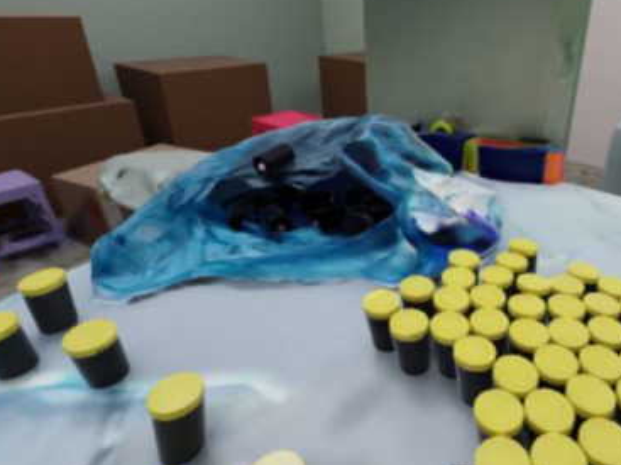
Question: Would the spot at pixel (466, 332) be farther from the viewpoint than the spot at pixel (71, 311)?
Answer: No.

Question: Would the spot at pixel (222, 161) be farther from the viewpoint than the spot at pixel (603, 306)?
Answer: Yes.

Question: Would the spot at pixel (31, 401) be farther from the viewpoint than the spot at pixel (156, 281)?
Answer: No.

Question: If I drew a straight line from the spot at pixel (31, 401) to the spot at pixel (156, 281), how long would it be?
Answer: 137 mm.

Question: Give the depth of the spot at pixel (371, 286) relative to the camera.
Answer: 467 mm.

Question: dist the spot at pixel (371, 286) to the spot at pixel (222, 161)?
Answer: 272 mm.

